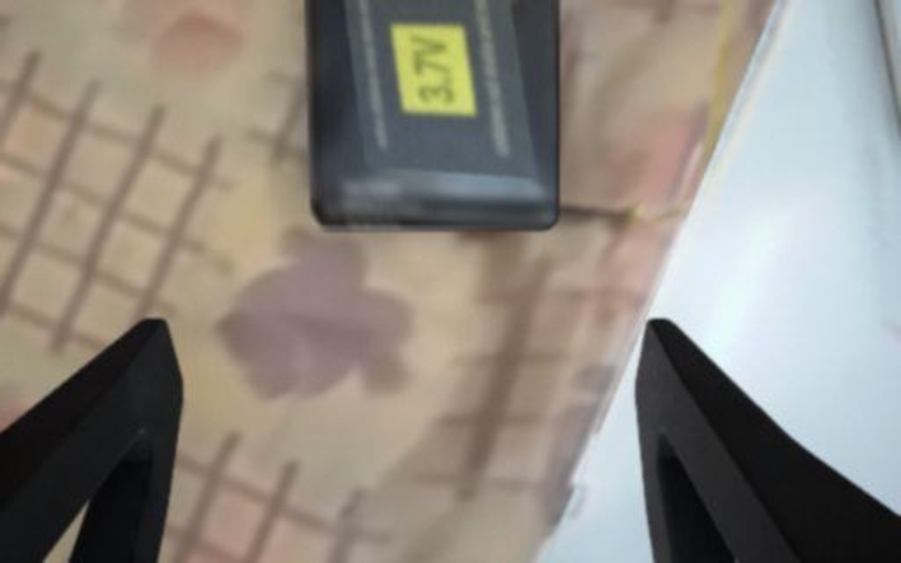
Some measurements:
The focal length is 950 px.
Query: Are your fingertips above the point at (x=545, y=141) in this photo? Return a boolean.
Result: false
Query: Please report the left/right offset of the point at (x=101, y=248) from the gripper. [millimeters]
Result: 63 mm left
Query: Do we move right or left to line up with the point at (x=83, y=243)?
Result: left
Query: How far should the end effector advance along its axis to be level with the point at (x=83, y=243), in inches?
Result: 2.1 in
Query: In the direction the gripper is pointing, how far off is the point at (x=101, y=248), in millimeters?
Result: 53 mm
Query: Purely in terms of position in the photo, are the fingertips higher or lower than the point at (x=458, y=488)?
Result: higher
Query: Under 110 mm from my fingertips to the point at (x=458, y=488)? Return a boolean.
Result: true
